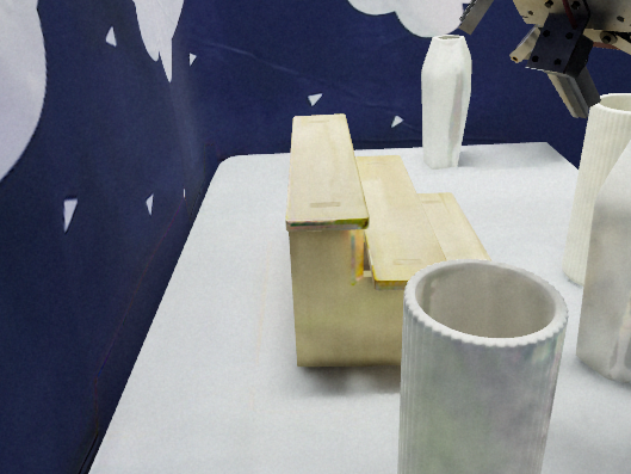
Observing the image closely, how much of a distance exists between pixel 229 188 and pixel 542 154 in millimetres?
562

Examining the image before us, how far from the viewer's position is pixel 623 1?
0.31 metres

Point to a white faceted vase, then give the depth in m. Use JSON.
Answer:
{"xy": [438, 82], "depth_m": 0.907}

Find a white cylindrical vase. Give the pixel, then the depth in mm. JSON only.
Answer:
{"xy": [487, 346], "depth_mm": 255}

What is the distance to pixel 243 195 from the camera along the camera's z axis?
0.92 m

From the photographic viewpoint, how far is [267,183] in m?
0.96

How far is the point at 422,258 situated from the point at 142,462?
28.9 cm

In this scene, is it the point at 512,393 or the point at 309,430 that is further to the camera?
the point at 309,430

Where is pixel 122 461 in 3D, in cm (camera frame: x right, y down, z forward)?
(-15.7, 18.1, 45.1)

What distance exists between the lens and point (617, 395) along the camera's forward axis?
509mm

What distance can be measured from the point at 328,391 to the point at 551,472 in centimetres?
18.4

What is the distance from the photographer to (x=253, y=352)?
0.57 meters

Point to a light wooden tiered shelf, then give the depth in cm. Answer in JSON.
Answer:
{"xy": [321, 192], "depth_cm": 49.3}

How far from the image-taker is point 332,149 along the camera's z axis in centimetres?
59.3

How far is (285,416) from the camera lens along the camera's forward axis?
49.2 cm

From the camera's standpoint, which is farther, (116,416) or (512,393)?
(116,416)

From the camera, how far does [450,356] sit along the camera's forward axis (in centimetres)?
26.6

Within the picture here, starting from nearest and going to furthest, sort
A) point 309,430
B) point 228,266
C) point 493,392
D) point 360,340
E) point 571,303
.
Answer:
1. point 493,392
2. point 309,430
3. point 360,340
4. point 571,303
5. point 228,266

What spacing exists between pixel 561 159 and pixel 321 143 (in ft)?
1.90

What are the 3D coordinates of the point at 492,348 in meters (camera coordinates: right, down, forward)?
(0.077, 0.048, 0.255)
